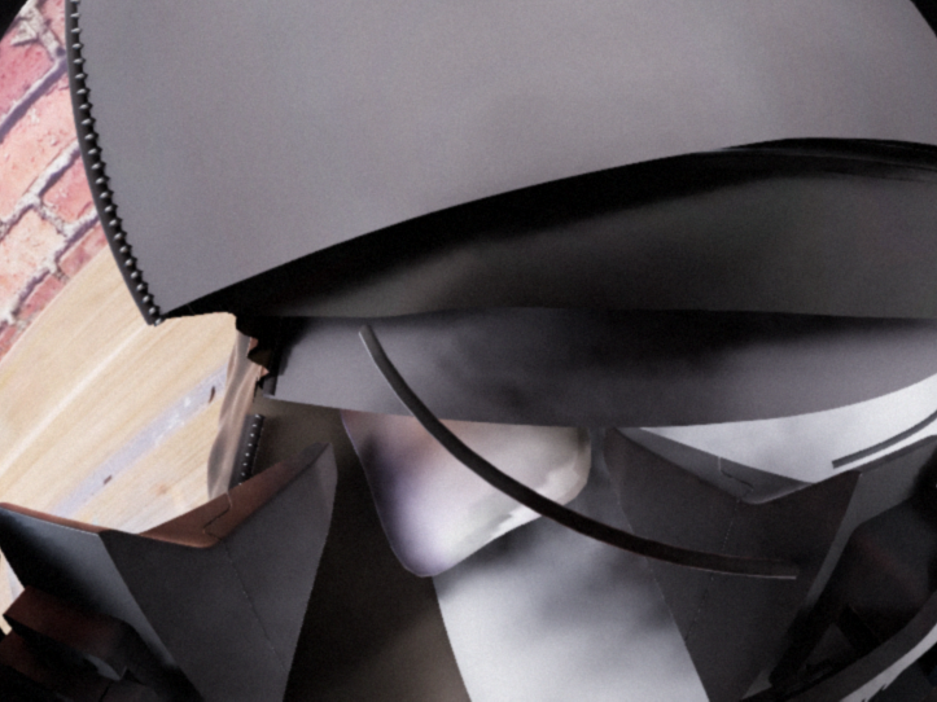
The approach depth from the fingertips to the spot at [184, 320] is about 7.2 inches.
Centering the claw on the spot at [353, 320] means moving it 1.2 inches to the left and 1.3 inches up.
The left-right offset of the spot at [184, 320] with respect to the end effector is 7.6 inches to the left.
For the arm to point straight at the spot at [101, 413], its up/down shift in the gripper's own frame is 2.8 inches down.
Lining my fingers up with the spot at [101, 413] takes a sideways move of 10.5 inches to the left.
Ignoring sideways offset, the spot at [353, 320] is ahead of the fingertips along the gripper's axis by 0.5 inches.
